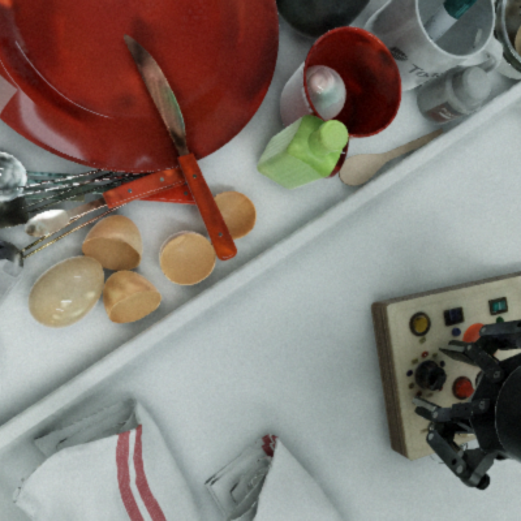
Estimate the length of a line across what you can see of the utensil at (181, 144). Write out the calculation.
Physical size ≈ 19.4 cm
Endpoints: (138, 43), (230, 257)
Size in the image = √((230 − 138)² + (257 − 43)²) = 233 px
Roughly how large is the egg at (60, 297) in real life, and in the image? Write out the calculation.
Physical size ≈ 6.2 cm
Endpoints: (36, 322), (97, 261)
Size in the image = √((97 − 36)² + (322 − 261)²) = 86 px
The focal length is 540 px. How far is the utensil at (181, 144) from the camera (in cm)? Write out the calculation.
Distance from the camera = focal length × physical size ÷ size in the image = 540 × 19.4 ÷ 233 = 45.0 cm
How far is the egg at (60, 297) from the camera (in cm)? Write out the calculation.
Distance from the camera = focal length × physical size ÷ size in the image = 540 × 6.2 ÷ 86 = 38.9 cm
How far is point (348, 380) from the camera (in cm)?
52.1
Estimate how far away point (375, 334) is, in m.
0.526
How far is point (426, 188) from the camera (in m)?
0.552
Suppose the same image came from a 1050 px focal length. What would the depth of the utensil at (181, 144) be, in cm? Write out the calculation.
Distance from the camera = focal length × physical size ÷ size in the image = 1050 × 19.4 ÷ 233 = 87.4 cm
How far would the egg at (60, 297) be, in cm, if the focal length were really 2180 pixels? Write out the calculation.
Distance from the camera = focal length × physical size ÷ size in the image = 2180 × 6.2 ÷ 86 = 157.2 cm
